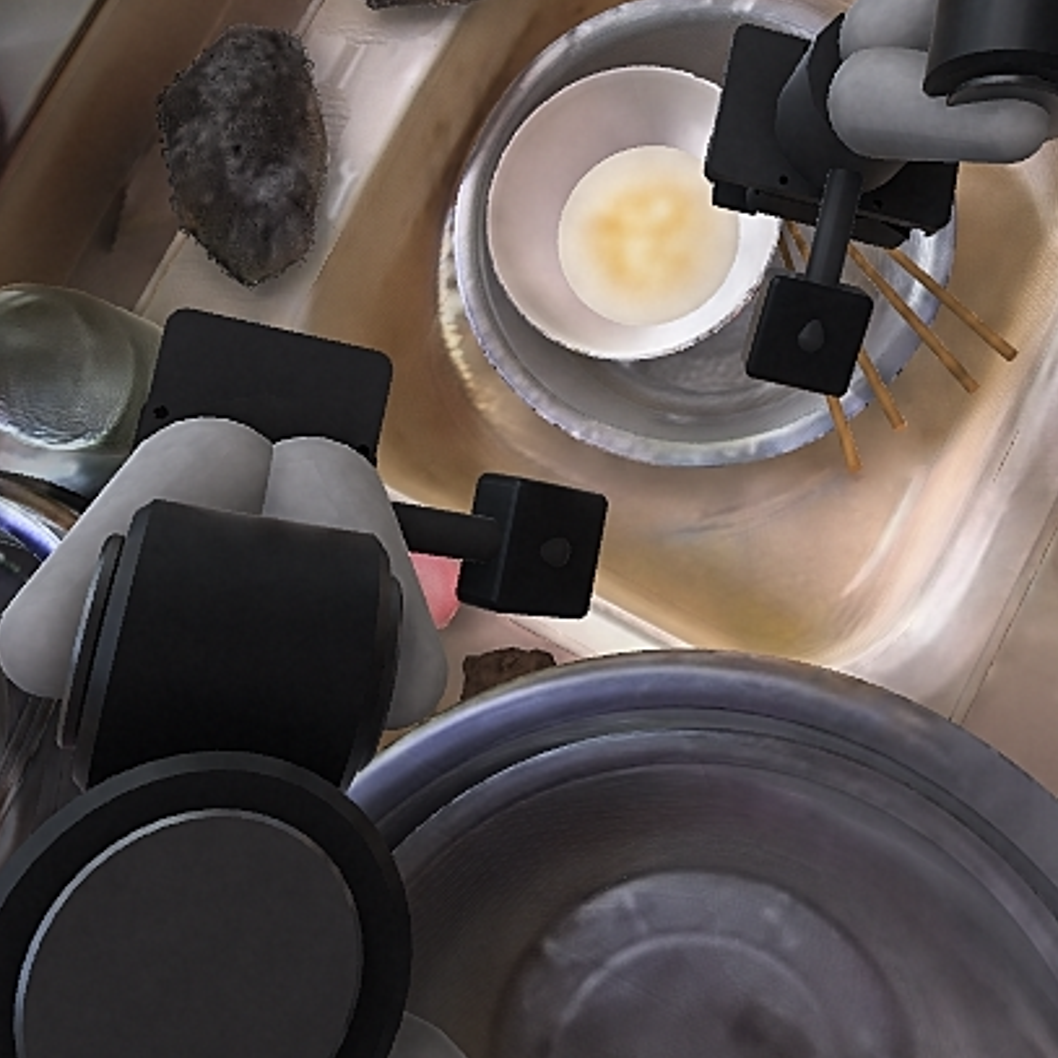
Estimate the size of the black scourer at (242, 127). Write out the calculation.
Actual size ~ 12.8 cm
Edges: (225, 26), (269, 280)
Size in the image = sqrt((269 - 225)**2 + (280 - 26)**2) = 258 px
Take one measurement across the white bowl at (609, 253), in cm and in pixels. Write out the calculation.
Actual size ~ 16.0 cm
Edges: (562, 88), (687, 348)
Size in the image = sqrt((687 - 562)**2 + (348 - 88)**2) = 288 px
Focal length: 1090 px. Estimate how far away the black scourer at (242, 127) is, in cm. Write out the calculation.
Distance from the camera = focal length * actual size / size in the image = 1090 * 12.8 / 258 = 54.1 cm
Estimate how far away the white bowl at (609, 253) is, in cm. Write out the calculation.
Distance from the camera = focal length * actual size / size in the image = 1090 * 16.0 / 288 = 60.6 cm
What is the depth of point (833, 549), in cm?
62.0
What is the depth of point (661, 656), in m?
0.376
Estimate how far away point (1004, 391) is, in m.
0.533
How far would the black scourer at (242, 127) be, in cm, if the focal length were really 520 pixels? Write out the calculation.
Distance from the camera = focal length * actual size / size in the image = 520 * 12.8 / 258 = 25.8 cm
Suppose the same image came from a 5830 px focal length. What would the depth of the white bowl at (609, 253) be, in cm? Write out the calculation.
Distance from the camera = focal length * actual size / size in the image = 5830 * 16.0 / 288 = 323.9 cm
